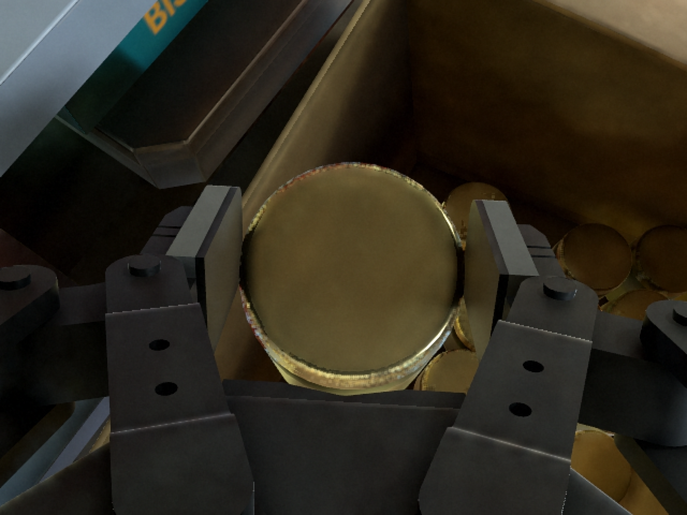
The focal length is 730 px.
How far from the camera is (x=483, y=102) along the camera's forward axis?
0.478 meters

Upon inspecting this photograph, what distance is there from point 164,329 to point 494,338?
0.135ft

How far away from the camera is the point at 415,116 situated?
53.7 centimetres

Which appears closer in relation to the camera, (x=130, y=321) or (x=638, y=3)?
(x=130, y=321)

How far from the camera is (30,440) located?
111mm

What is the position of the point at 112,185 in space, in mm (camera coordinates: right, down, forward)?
(-135, -42, 430)

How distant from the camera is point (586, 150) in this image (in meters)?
0.476

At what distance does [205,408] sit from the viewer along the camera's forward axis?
0.255 feet

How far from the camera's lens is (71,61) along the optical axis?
9.91 inches

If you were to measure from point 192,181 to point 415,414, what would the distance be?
359 millimetres

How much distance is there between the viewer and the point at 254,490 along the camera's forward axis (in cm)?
7.5

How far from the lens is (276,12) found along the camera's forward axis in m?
0.399

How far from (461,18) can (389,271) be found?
28.7 cm

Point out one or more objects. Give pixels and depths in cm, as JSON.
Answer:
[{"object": "dark angular container", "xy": [256, 104], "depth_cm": 42.9}]

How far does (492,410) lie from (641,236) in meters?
0.477

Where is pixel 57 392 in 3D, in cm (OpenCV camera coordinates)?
(-4.4, 2.1, 11.4)

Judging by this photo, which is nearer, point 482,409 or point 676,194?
point 482,409

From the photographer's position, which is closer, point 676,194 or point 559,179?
point 676,194
